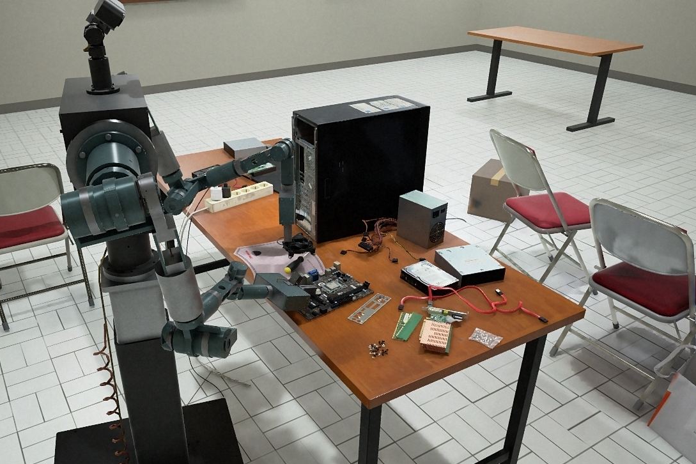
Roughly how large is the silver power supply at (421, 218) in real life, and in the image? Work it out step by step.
Physical size ≈ 18.0 cm
Edges: (418, 245), (424, 193)
Apparent size = √((424 - 418)² + (245 - 193)²) = 52 px
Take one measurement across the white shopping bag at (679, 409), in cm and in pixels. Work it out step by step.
Physical size ≈ 38.7 cm
Edges: (679, 346), (679, 452)
Apparent size = 452 - 346 = 106 px
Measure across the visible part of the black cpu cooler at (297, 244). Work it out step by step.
Physical size ≈ 9.9 cm
Edges: (282, 247), (313, 243)
Apparent size = √((313 - 282)² + (247 - 243)²) = 31 px
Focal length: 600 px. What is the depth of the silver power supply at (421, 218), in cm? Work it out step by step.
Depth = focal length · physical size / apparent size = 600 · 18.0 / 52 = 207.7 cm
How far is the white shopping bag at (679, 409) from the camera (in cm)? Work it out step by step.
Depth = focal length · physical size / apparent size = 600 · 38.7 / 106 = 219.1 cm
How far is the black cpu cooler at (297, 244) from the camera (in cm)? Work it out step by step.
Depth = focal length · physical size / apparent size = 600 · 9.9 / 31 = 191.6 cm
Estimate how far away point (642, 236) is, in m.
2.15
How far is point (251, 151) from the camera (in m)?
2.81
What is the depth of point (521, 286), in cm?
179.1
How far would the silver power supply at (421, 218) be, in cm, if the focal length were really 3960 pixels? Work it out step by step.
Depth = focal length · physical size / apparent size = 3960 · 18.0 / 52 = 1370.8 cm
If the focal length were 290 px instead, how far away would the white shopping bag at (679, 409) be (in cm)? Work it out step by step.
Depth = focal length · physical size / apparent size = 290 · 38.7 / 106 = 105.9 cm
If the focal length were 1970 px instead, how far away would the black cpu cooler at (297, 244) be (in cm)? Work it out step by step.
Depth = focal length · physical size / apparent size = 1970 · 9.9 / 31 = 629.1 cm
